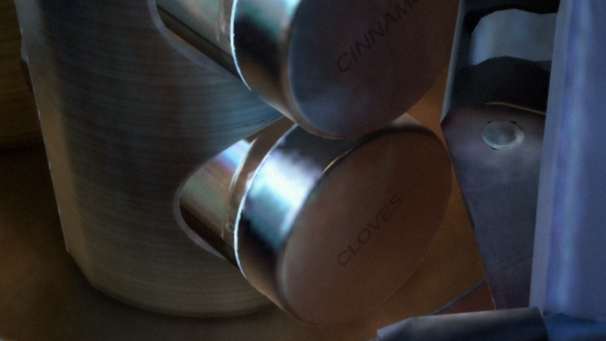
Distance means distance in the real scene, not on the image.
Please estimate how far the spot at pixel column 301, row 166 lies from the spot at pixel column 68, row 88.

4.6 centimeters

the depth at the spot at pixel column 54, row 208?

37.7 centimeters

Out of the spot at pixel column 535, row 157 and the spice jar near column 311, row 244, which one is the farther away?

The spice jar near column 311, row 244

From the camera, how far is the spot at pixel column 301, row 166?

30.2 centimeters

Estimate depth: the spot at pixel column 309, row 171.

30.1 centimeters

